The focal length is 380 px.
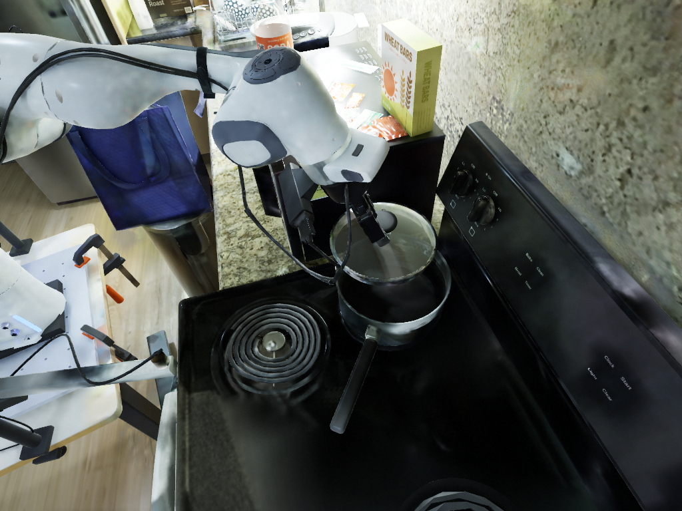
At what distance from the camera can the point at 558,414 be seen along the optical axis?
569 mm

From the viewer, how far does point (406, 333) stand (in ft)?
2.135

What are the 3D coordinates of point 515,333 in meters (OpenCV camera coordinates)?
(0.289, 0.129, 0.634)

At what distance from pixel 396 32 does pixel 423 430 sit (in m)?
0.669

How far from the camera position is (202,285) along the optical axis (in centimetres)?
159.6

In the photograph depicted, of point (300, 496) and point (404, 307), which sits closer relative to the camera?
point (300, 496)

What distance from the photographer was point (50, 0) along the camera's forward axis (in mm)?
1685

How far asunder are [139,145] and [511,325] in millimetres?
1132

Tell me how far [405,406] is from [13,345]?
91.3 centimetres

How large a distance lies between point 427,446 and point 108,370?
475mm

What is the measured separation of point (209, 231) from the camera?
1.433 metres

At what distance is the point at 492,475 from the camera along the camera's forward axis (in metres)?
0.567

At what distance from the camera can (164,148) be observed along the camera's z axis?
1192 millimetres

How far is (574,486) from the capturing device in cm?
55.1

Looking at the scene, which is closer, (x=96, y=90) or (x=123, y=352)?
(x=96, y=90)

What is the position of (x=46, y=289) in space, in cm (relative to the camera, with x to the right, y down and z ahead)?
(-72.3, 8.3, 94.3)

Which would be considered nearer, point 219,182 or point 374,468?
point 374,468
